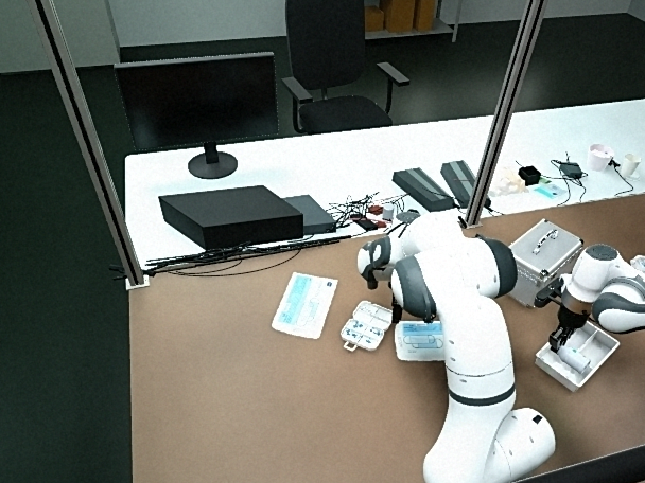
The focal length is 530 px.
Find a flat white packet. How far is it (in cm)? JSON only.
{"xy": [308, 290], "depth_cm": 167.5}
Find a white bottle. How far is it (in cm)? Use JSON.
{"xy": [578, 364], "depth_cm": 144.5}
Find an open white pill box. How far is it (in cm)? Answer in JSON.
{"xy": [363, 333], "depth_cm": 156.1}
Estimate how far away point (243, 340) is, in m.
1.535
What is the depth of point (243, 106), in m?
2.012
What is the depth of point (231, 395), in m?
1.401
